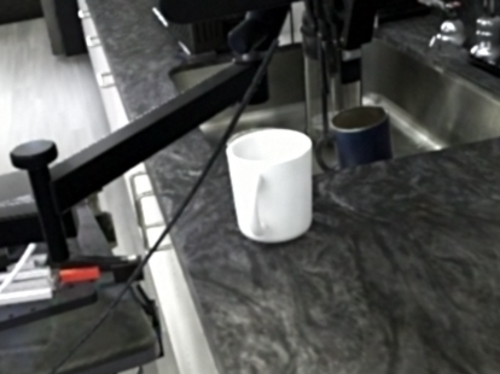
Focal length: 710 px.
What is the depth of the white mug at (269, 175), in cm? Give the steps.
Actual size: about 11.6 cm
Edge pixels: (269, 130), (269, 242)
Size in the image = 242 - 130 = 112 px
Distance = focal length * actual size / size in the image = 710 * 11.6 / 112 = 73.5 cm
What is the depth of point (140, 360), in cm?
74.4
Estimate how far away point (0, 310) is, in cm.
81.8
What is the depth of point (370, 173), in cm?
81.1
